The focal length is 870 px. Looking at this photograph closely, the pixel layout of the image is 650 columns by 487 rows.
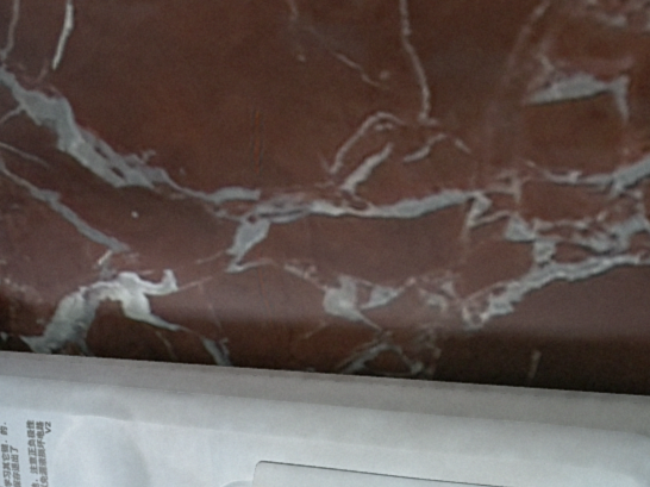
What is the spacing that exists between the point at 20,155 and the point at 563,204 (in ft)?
0.375

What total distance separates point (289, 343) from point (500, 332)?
0.043 m

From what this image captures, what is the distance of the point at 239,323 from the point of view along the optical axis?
181 mm

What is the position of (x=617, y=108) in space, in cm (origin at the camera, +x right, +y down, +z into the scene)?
(5.0, -2.3, 14.8)

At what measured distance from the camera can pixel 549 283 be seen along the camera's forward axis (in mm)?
158

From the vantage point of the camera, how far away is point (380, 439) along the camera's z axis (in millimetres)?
152

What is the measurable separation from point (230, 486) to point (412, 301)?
0.049m

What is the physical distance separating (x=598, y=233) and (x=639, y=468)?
0.134 feet

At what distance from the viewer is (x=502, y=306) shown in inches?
6.38

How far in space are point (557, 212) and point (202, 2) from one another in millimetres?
78

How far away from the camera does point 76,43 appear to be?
0.591 ft

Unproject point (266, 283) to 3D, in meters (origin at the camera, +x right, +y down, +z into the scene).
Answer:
(-0.012, 0.008, 0.177)

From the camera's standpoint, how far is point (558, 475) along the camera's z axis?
0.143 metres

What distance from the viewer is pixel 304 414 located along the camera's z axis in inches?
6.23

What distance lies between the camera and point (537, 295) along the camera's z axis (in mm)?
159

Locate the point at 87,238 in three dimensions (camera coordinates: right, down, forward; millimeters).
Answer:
(-51, -1, 189)

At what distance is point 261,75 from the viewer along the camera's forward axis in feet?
0.552
